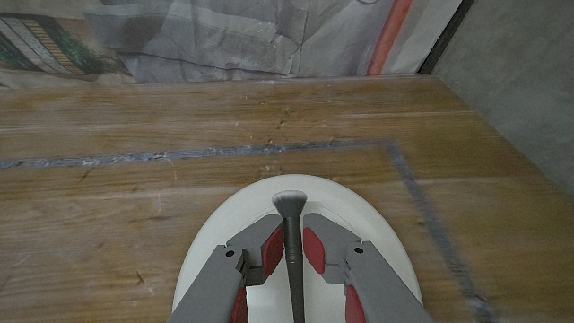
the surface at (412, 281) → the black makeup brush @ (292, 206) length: 15.4 centimeters
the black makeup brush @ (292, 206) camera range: 17.7 centimeters
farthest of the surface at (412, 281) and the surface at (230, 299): the surface at (412, 281)
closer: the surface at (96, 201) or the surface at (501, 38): the surface at (96, 201)
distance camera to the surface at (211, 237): 21.2 centimeters
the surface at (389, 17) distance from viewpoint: 41.6 centimeters
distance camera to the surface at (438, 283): 21.3 centimeters
